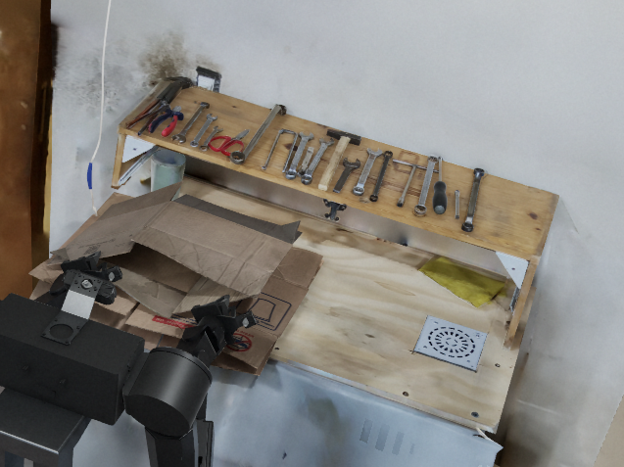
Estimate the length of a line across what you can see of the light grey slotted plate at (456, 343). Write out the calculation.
True size ≈ 14.9 cm
Edges: (420, 332), (481, 352)
Size in the image = √((481 − 420)² + (352 − 332)²) = 64 px
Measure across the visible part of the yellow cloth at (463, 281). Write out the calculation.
True size ≈ 20.2 cm
Edges: (421, 268), (497, 293)
Size in the image = √((497 − 421)² + (293 − 268)²) = 80 px
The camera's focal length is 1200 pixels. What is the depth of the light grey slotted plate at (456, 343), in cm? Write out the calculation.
Depth = focal length × true size / size in the image = 1200 × 14.9 / 64 = 279.4 cm
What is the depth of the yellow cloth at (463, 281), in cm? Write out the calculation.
Depth = focal length × true size / size in the image = 1200 × 20.2 / 80 = 303.0 cm
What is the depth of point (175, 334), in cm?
267.8
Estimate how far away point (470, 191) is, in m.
2.88
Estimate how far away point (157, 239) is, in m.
2.69
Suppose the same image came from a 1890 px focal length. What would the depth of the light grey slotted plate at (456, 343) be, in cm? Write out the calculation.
Depth = focal length × true size / size in the image = 1890 × 14.9 / 64 = 440.0 cm
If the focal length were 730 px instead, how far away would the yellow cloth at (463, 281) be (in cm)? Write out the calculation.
Depth = focal length × true size / size in the image = 730 × 20.2 / 80 = 184.3 cm
